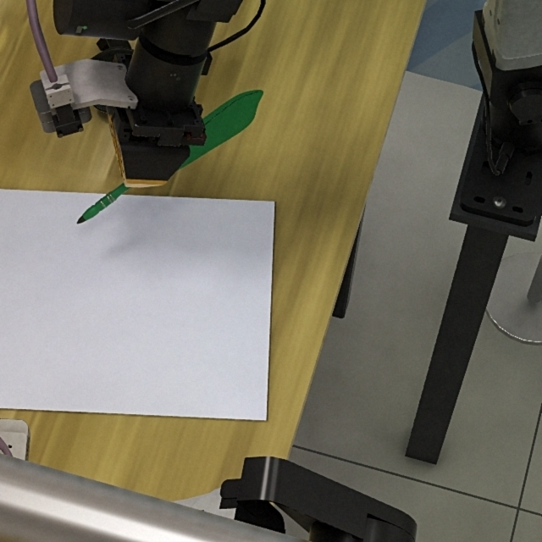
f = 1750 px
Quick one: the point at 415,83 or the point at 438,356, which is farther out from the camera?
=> In this photo, of the point at 438,356 and the point at 415,83, the more distant one is the point at 415,83.
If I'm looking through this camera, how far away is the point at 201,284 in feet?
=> The depth of the point at 201,284 is 5.0 ft.
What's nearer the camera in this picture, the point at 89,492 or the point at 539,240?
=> Of the point at 89,492 and the point at 539,240, the camera is closer to the point at 89,492.
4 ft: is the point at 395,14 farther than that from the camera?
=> yes
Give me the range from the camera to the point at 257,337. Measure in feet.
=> As far as I can tell, the point at 257,337 is 4.9 ft from the camera.
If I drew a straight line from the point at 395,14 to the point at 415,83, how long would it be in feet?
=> Measured in 3D, the distance from the point at 395,14 to the point at 415,83 is 2.9 ft.
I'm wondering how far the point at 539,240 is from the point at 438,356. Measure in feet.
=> Straight-line distance, the point at 438,356 to the point at 539,240: 1.6 ft.
